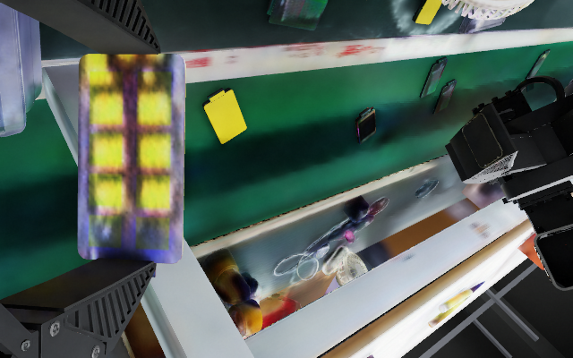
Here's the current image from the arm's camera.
- Determine the distance from the point at (x=557, y=206) to the white rail near (x=337, y=57). [centimetres] No need to be exact.
- About 44 centimeters.
- Depth estimate for the white rail near (x=337, y=57), please. [centimetres] No need to be exact.
- About 69 centimeters.
- What's the distance to the point at (x=463, y=145) from the camera position? [centimetres] No need to be exact.
- About 23 centimeters.
- Can you tell how far the point at (x=186, y=309) is from the camera? [centimetres] No need to be exact.
- About 27 centimeters.
- Of the two, the point at (x=43, y=302) and the point at (x=164, y=316), which is closest to the camera?
- The point at (x=43, y=302).
- dist the point at (x=186, y=309) to the point at (x=43, y=302)? [centimetres] No need to be exact.
- About 15 centimeters.
- Camera distance of the point at (x=460, y=80)? [centimetres] No need to be exact.
- About 105 centimeters.
- Please tell me whether the point at (x=557, y=206) or the point at (x=389, y=120) is farther from the camera.
- The point at (x=389, y=120).
